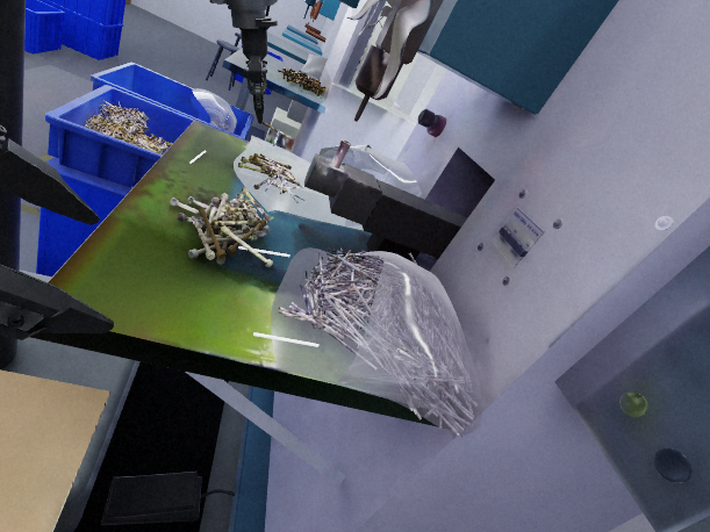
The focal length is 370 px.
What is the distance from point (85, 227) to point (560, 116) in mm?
1241

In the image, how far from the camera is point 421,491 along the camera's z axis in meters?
0.55

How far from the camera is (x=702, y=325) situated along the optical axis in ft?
1.07

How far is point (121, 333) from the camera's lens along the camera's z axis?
1.093ft

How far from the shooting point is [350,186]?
0.58 meters

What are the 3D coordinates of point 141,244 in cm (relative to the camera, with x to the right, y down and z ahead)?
(-25.8, -2.7, 43.3)

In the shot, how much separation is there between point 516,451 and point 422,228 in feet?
1.12

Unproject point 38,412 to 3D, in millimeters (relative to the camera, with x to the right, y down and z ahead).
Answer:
(-326, 150, 371)

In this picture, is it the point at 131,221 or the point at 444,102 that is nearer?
the point at 131,221

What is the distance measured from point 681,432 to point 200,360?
0.41 meters

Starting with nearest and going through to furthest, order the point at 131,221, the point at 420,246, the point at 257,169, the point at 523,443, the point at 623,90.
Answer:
the point at 623,90 < the point at 131,221 < the point at 523,443 < the point at 420,246 < the point at 257,169

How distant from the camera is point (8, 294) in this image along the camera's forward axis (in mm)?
129

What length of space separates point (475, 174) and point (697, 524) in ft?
1.81

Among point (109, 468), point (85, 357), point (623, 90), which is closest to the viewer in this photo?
point (623, 90)

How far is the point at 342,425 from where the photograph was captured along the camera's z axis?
75.6cm

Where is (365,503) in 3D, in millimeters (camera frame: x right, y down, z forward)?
(13, 369, 603)

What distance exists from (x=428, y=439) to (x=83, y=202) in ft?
1.58

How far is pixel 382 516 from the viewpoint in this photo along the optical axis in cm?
58.3

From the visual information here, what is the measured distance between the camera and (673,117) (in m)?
0.35

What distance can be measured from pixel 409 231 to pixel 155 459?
944mm

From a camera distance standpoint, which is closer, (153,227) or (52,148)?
(153,227)

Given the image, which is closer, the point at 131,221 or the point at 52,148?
the point at 131,221

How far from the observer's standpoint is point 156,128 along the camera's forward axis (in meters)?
1.32
